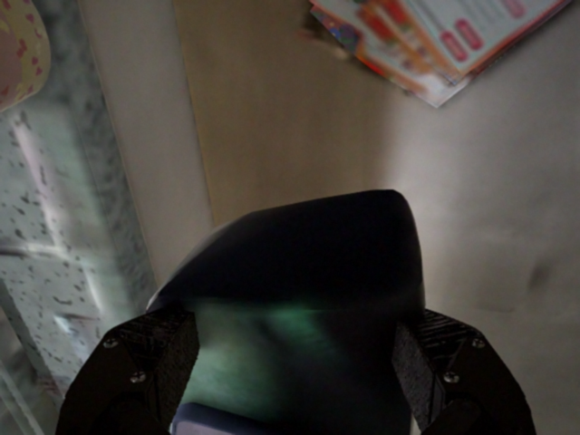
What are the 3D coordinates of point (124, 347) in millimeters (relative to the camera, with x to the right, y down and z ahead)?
(-57, 45, 149)

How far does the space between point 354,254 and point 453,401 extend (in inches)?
2.71

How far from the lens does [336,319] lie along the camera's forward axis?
170 mm

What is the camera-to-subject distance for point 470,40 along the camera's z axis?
310 millimetres

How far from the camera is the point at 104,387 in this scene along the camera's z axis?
129mm

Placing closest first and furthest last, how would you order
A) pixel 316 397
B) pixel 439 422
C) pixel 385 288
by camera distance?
pixel 439 422
pixel 385 288
pixel 316 397

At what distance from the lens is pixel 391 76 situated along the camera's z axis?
343mm

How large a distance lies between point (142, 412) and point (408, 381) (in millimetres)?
94

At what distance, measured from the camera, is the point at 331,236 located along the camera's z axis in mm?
183

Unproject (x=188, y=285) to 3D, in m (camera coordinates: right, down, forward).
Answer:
(-0.042, 0.028, 0.180)

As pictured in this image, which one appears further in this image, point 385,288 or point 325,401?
point 325,401

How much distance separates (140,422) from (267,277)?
7.5cm

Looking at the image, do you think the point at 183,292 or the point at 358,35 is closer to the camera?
the point at 183,292

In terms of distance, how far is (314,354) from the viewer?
0.18 meters

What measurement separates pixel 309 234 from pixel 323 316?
3.6 cm

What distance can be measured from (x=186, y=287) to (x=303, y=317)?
0.165 ft

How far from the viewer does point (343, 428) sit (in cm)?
20.2

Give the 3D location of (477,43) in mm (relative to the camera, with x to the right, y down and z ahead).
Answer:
(134, -125, 310)

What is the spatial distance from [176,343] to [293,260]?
0.182 feet

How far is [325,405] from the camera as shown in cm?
19.5

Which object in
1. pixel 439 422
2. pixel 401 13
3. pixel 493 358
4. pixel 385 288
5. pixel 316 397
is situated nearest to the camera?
pixel 439 422

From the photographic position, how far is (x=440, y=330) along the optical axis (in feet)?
0.53

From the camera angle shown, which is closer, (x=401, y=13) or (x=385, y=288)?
(x=385, y=288)
